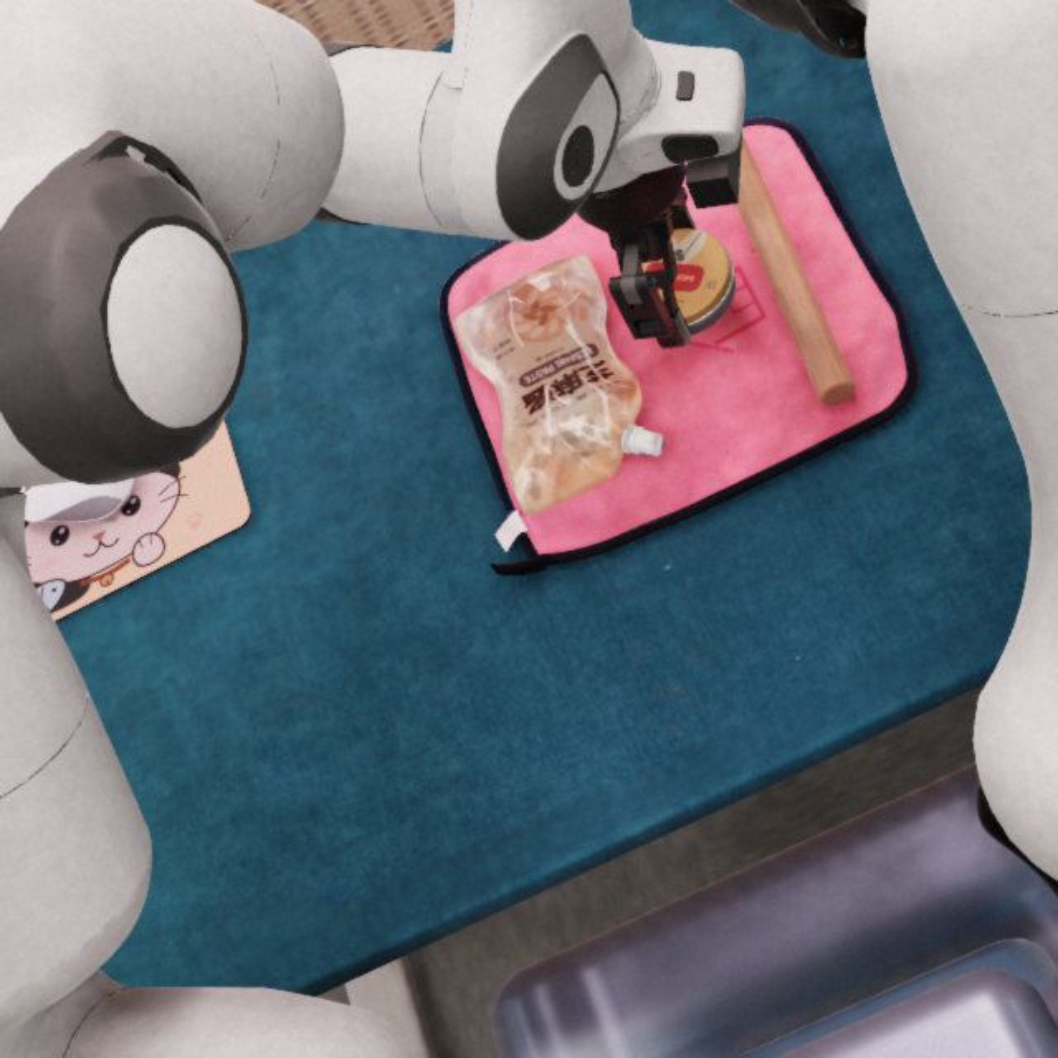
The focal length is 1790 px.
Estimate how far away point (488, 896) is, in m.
1.099
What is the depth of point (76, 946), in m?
0.628
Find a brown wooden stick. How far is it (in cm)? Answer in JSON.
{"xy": [794, 286], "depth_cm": 119.1}
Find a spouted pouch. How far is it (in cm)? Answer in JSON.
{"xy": [584, 395], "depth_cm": 121.2}
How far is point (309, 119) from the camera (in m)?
0.729
